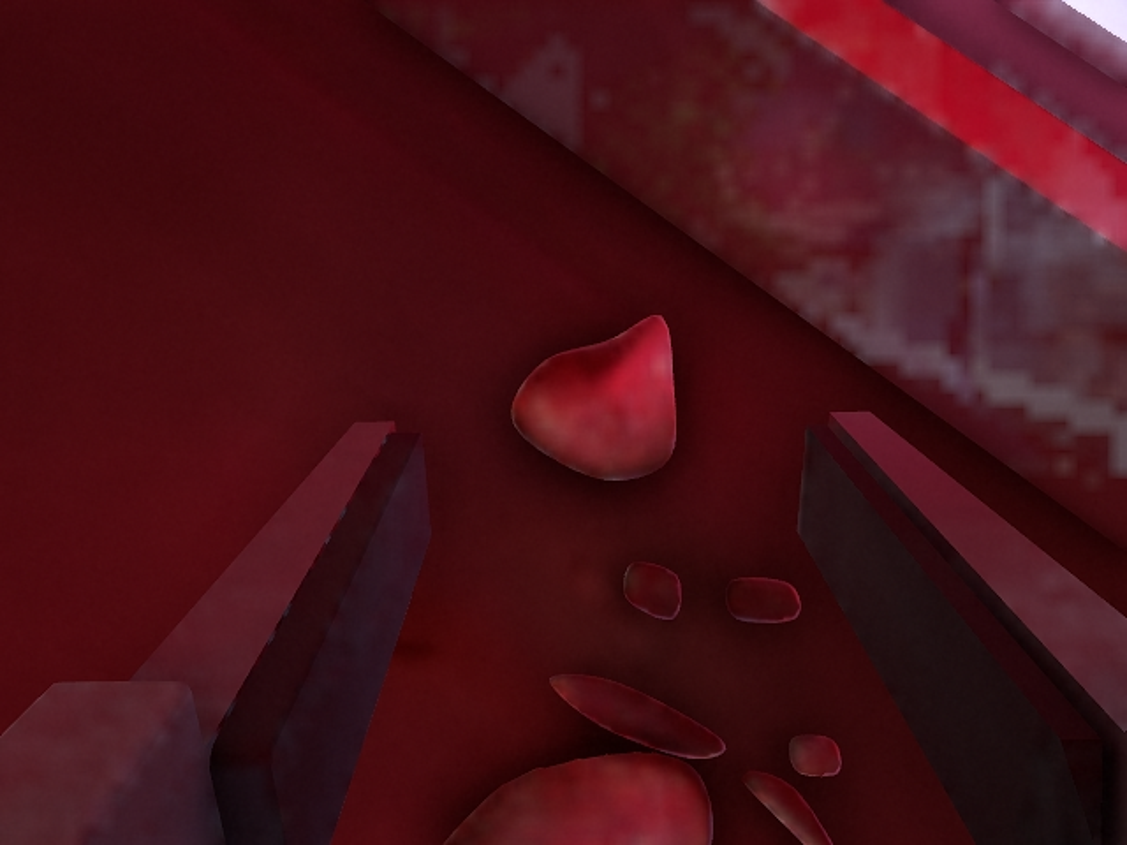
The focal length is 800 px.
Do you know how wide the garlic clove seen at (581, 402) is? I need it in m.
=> 0.020 meters.
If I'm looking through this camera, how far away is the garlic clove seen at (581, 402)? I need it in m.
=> 0.098 meters.
